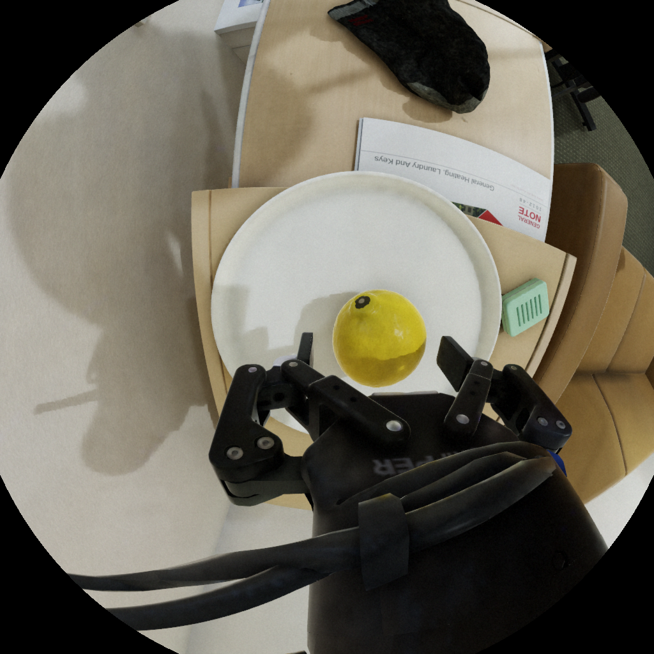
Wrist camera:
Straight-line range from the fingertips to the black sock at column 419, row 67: 252 mm.
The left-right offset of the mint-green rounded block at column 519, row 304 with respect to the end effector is 144 mm right.
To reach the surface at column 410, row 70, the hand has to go right.
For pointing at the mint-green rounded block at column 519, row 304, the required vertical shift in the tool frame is up.
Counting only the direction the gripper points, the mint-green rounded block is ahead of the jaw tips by 22 mm.
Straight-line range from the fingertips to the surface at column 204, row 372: 370 mm.
